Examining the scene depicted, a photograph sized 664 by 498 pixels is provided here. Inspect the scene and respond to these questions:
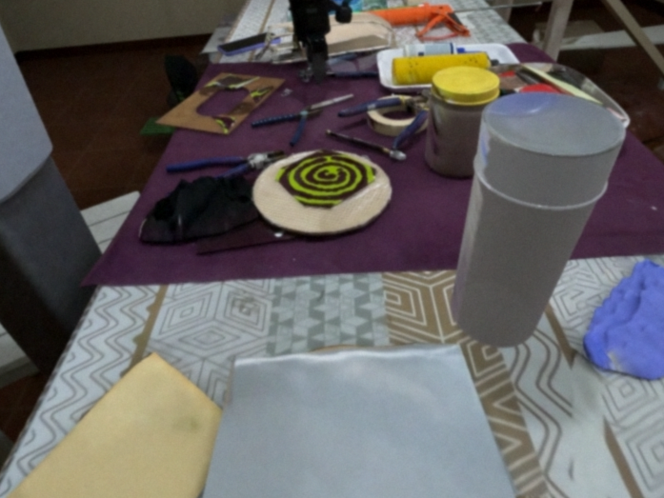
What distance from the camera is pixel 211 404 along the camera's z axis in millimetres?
437

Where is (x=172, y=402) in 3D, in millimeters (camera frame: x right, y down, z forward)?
(-150, 136, 440)

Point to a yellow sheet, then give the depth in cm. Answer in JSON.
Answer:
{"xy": [152, 448], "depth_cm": 41.3}

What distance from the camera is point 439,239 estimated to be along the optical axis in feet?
1.866

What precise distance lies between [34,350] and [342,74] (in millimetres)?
722

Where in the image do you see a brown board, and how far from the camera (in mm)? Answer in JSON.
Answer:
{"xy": [188, 115], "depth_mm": 830}

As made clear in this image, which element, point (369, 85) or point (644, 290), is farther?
point (369, 85)

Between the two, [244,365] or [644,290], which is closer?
[244,365]

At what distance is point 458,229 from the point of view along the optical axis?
1.897 feet

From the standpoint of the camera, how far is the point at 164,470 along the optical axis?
1.315 ft

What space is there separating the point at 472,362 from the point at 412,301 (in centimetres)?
8.6

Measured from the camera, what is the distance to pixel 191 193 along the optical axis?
58.5cm

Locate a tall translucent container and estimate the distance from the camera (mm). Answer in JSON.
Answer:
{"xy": [494, 269], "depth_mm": 386}

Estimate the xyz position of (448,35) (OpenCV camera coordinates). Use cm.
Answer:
(28.7, -53.7, 103.8)

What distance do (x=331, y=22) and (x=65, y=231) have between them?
71.8 cm

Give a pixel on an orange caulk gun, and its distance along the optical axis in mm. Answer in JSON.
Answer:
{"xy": [414, 16], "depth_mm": 1095}

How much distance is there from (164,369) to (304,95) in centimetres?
60.6

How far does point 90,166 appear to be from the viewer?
6.830 ft

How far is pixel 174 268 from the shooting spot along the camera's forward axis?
561 mm

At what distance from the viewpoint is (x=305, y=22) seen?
70.2cm
